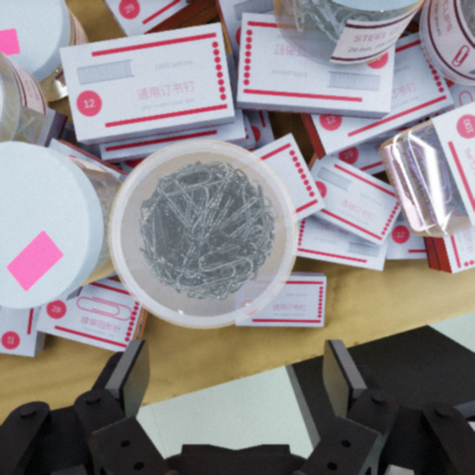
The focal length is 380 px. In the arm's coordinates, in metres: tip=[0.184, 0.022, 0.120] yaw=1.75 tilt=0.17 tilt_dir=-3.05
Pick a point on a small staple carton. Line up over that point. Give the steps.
Small staple carton: pixel (351, 186)
Where the gripper would land: (235, 315)
Error right in the image ≈ 0.058 m
Error up in the image ≈ 0.078 m
Image right, in the arm's axes = (cos(yaw), sin(yaw)) = (cos(1.75), sin(1.75)) = (-0.178, 0.984)
Image up, in the arm's axes = (-sin(yaw), cos(yaw)) = (-0.984, -0.178)
Move = error right × image right + error up × image up = 0.058 × (-0.178, 0.984) + 0.078 × (-0.984, -0.178) = (-0.087, 0.043) m
New position = tip + move = (0.184, 0.022) + (-0.087, 0.043) = (0.097, 0.065) m
Length of the move = √((-0.087)² + 0.043²) = 0.097 m
Lined up to begin with (within 0.02 m)? 0.097 ≥ 0.02, so no
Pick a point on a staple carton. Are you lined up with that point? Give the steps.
Staple carton: pixel (148, 74)
Where the gripper would land: (235, 315)
Error right in the image ≈ -0.038 m
Error up in the image ≈ 0.123 m
Image right, in the arm's axes = (cos(yaw), sin(yaw)) = (cos(1.75), sin(1.75)) = (-0.178, 0.984)
Image up, in the arm's axes = (-sin(yaw), cos(yaw)) = (-0.984, -0.178)
Move = error right × image right + error up × image up = -0.038 × (-0.178, 0.984) + 0.123 × (-0.984, -0.178) = (-0.114, -0.059) m
New position = tip + move = (0.184, 0.022) + (-0.114, -0.059) = (0.070, -0.037) m
Length of the move = √((-0.114)² + (-0.059)²) = 0.128 m
Lined up (within 0.02 m)? 0.128 ≥ 0.02, so no
